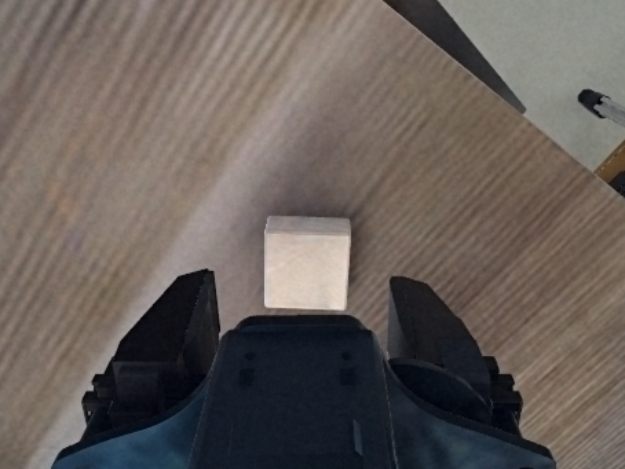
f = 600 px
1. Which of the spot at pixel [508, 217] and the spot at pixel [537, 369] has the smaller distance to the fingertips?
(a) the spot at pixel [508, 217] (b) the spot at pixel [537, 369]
(a)
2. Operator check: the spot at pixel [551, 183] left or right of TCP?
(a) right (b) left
(a)
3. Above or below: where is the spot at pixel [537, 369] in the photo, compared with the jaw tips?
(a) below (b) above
(a)
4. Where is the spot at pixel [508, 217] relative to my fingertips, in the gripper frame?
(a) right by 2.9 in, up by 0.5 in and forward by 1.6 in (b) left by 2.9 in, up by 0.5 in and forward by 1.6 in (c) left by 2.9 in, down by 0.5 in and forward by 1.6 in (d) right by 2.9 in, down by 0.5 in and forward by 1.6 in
(a)
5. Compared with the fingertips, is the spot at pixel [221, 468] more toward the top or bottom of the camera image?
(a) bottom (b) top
(a)
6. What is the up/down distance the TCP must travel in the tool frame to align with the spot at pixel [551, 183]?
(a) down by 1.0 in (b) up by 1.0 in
(b)
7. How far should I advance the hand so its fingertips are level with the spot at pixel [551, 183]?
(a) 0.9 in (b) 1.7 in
(b)
